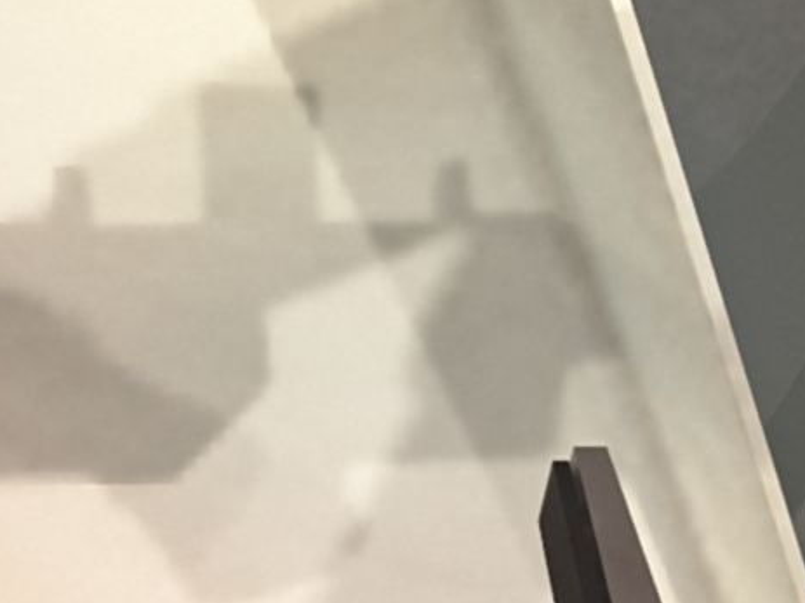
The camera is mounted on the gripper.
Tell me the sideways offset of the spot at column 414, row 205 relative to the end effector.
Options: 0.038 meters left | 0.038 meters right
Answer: 0.038 meters right
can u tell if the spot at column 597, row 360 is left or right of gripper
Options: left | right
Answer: right
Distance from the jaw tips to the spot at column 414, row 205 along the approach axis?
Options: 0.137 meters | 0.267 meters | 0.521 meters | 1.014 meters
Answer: 0.137 meters
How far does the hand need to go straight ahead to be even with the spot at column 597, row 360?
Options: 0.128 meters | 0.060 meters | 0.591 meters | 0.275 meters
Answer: 0.128 meters
